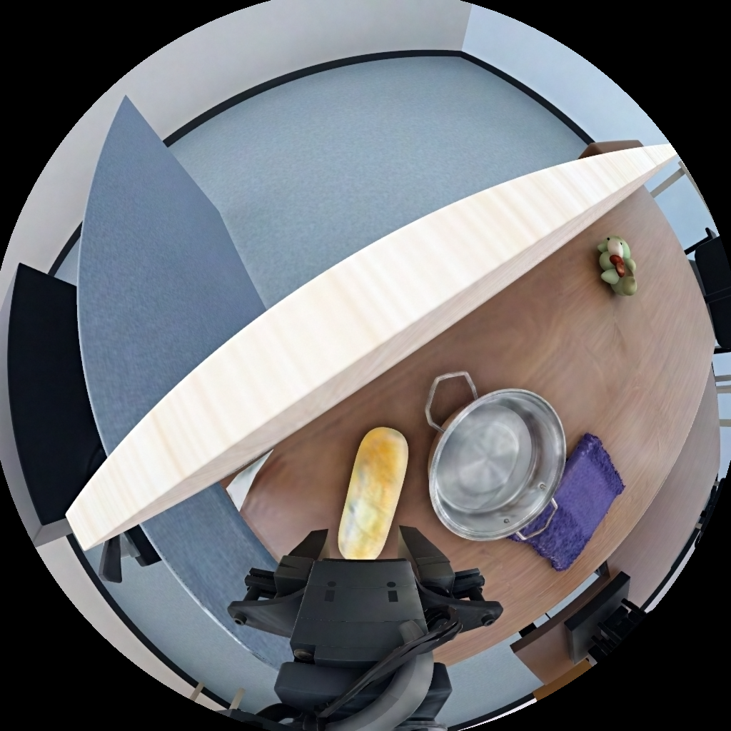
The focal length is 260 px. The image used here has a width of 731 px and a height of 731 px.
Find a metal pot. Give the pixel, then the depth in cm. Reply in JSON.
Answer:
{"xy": [473, 456], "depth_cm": 16.7}

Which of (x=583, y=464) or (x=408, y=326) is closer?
(x=408, y=326)

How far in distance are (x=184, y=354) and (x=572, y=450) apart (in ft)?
1.385

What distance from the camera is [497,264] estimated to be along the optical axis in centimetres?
3.9

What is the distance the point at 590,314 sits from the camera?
0.578ft

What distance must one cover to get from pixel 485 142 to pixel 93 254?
1788mm

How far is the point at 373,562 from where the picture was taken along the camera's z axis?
0.197 feet

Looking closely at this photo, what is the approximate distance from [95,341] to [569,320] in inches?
15.84

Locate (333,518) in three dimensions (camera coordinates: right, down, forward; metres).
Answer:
(-0.023, 0.111, 0.166)

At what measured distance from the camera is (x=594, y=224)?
0.610 feet

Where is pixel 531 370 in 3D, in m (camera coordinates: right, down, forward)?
(0.128, 0.004, 0.173)

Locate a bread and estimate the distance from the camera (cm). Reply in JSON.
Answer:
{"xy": [367, 535], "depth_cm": 14.1}

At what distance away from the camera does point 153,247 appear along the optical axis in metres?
0.282

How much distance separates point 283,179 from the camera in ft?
3.287

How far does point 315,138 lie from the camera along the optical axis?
1.032 meters

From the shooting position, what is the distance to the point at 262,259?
95.8 cm

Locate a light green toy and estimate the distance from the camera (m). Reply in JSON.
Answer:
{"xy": [619, 266], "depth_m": 0.150}

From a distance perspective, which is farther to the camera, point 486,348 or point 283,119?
point 283,119

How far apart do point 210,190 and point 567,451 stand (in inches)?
65.93

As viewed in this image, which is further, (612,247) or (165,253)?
(165,253)
